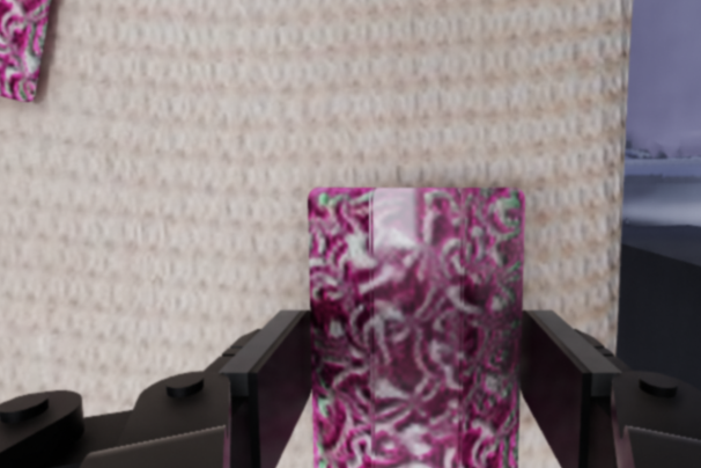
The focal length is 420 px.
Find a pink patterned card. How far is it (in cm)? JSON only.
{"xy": [433, 407], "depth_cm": 9.9}
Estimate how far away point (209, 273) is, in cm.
14.7
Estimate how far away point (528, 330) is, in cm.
10.1
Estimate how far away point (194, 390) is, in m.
0.061
